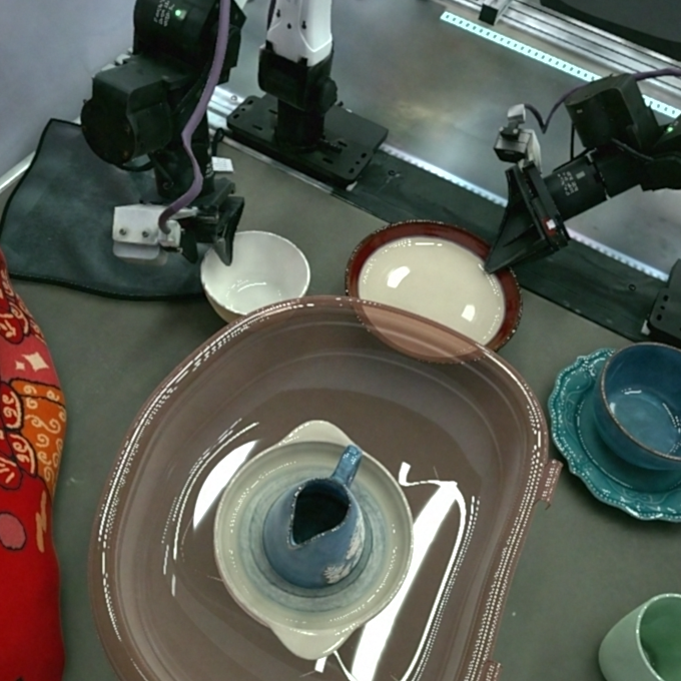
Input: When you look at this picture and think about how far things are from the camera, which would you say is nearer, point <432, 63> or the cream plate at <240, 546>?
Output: cream plate at <240, 546>
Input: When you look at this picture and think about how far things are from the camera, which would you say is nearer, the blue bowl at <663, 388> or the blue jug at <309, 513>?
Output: blue jug
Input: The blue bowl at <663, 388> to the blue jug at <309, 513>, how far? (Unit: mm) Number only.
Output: 428
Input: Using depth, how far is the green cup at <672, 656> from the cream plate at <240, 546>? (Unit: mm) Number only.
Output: 407
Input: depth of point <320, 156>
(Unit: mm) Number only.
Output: 934
